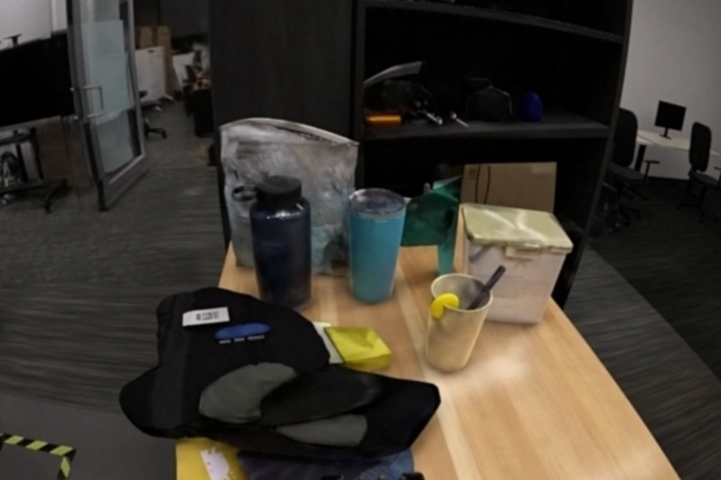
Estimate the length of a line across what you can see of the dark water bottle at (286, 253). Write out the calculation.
Actual size ≈ 8.9 cm
Edges: (253, 255), (311, 253)
Size in pixels = √((311 - 253)² + (255 - 253)²) = 58 px
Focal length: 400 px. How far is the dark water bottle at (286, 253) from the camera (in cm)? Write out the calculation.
Depth = focal length · actual size / size in pixels = 400 · 8.9 / 58 = 61.4 cm
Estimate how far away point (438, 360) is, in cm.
52.0
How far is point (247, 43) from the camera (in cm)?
94.6
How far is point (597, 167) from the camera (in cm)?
134.5
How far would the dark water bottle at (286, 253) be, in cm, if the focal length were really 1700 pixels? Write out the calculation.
Depth = focal length · actual size / size in pixels = 1700 · 8.9 / 58 = 260.9 cm
